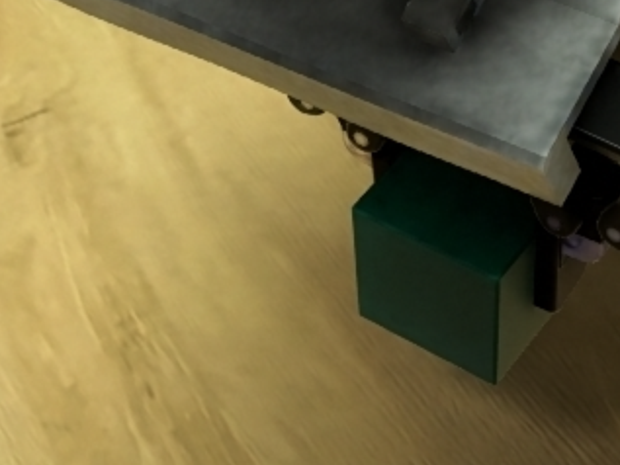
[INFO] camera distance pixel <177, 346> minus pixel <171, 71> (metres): -0.101
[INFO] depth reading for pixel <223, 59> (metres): 0.334
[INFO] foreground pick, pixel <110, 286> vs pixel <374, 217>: pixel <374, 217>
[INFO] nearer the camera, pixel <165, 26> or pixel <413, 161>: pixel <165, 26>
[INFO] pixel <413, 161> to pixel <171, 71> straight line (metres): 0.219
